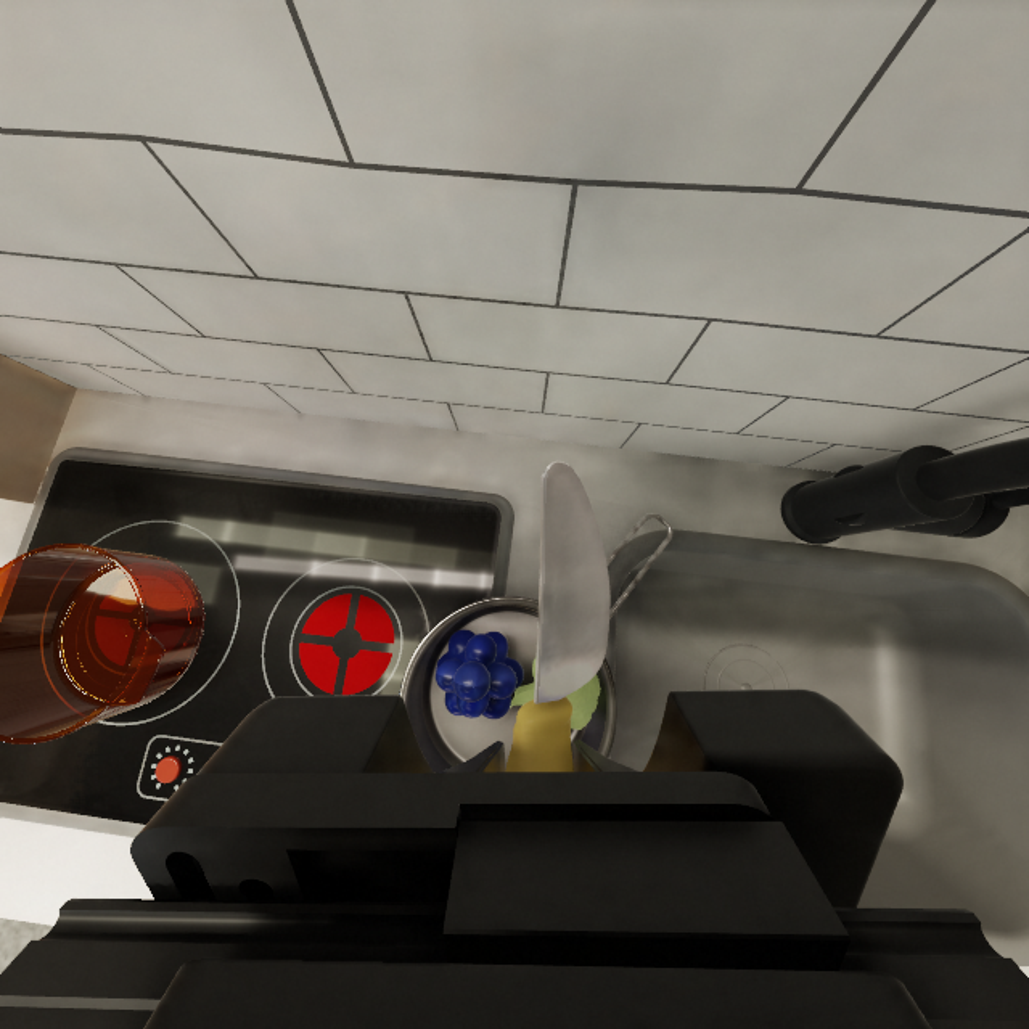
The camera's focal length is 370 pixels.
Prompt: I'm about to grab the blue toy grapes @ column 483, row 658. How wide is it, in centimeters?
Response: 4.4 cm

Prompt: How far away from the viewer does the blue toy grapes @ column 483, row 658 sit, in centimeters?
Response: 17.5 cm

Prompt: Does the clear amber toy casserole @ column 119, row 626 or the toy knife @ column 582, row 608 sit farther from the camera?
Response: the clear amber toy casserole

